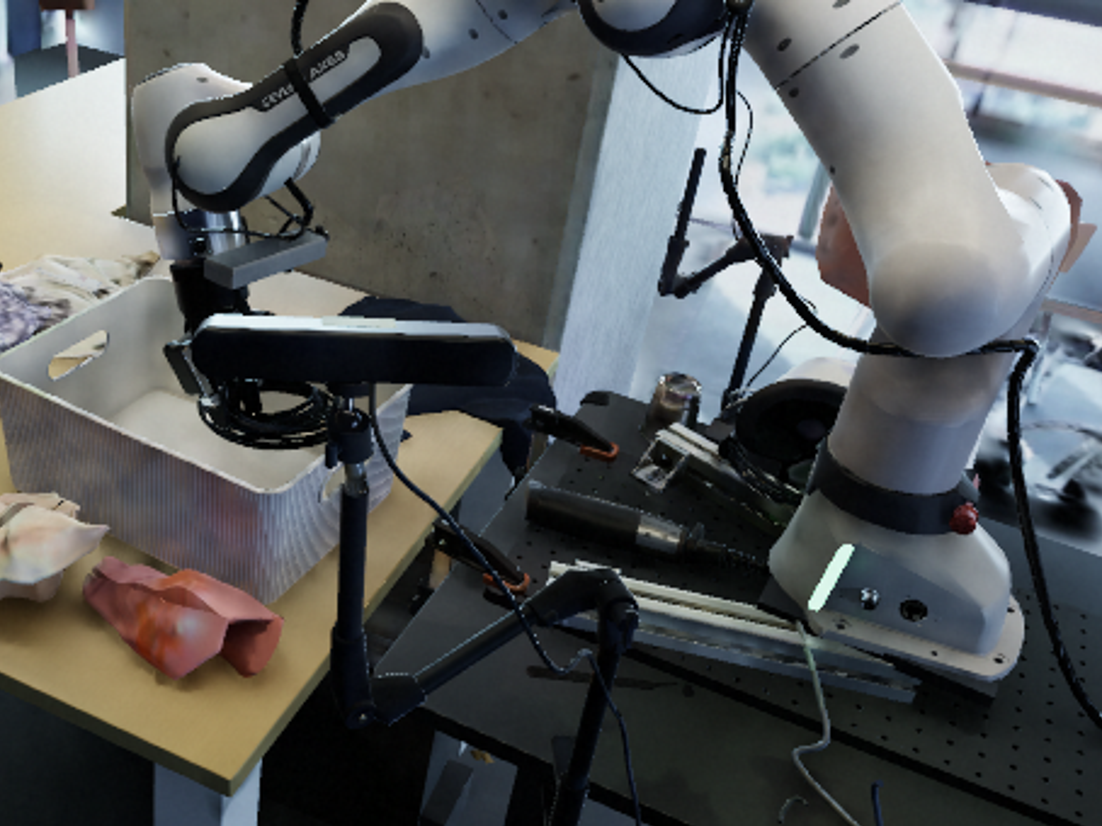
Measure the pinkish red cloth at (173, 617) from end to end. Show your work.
Actual size: about 20.3 cm
Edges: (87, 575), (266, 664)
Size in the image = sqrt((266 - 87)^2 + (664 - 575)^2) = 200 px
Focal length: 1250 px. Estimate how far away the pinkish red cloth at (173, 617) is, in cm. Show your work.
Depth = focal length * actual size / size in the image = 1250 * 20.3 / 200 = 126.9 cm
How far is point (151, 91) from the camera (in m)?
1.18
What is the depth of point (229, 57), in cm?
181.2
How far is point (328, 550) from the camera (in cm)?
135.5
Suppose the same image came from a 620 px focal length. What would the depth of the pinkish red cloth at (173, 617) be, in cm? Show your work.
Depth = focal length * actual size / size in the image = 620 * 20.3 / 200 = 62.9 cm
